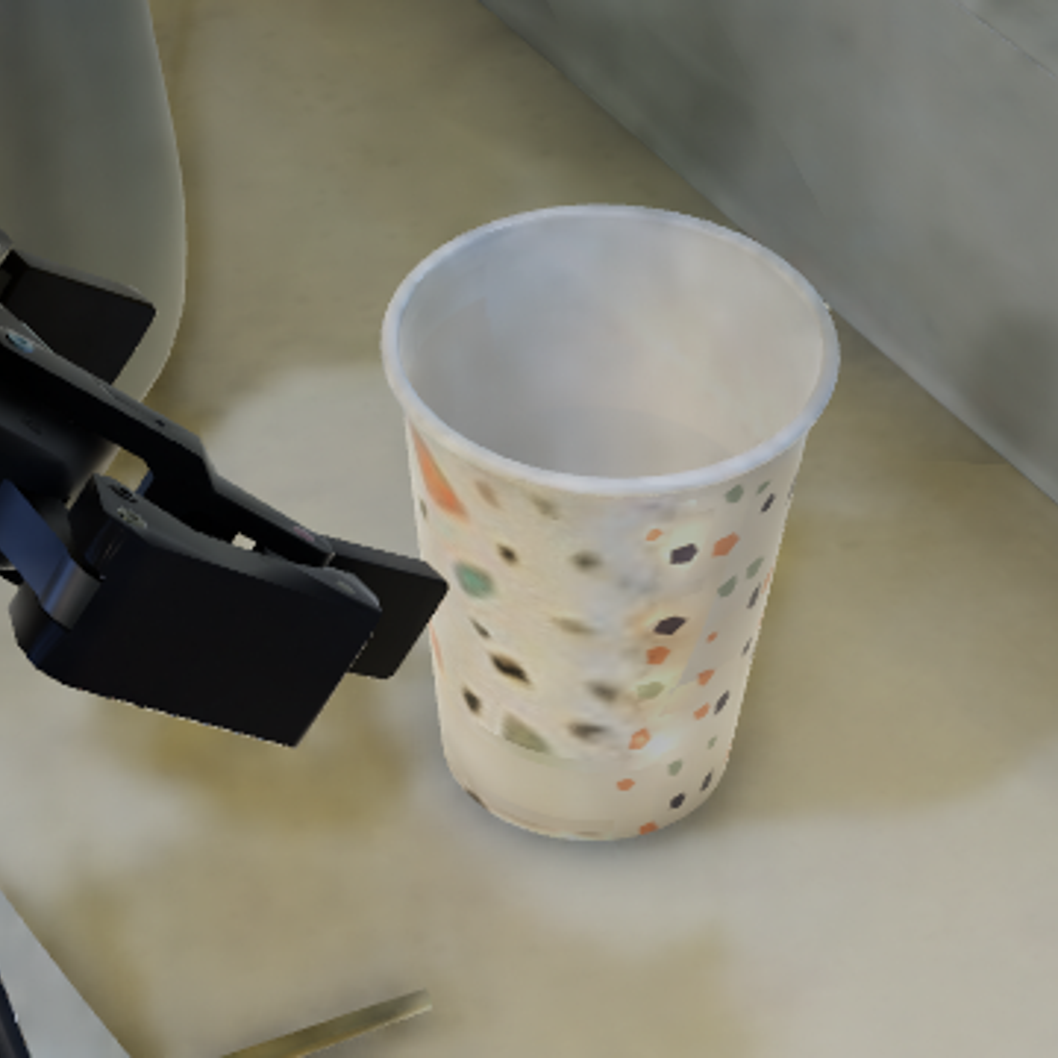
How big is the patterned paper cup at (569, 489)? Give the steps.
Real span ≈ 12.7 cm
Endpoints: (479, 804), (650, 209)
Apparent span = √((650 − 479)² + (804 − 209)²) = 619 px
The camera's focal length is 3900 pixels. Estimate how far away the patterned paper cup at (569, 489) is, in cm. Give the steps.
Depth = focal length × real span / apparent span = 3900 × 12.7 / 619 = 80.0 cm
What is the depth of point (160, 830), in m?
0.802
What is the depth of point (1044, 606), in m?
0.855
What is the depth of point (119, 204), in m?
0.845
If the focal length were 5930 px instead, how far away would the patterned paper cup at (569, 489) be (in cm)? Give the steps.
Depth = focal length × real span / apparent span = 5930 × 12.7 / 619 = 121.7 cm
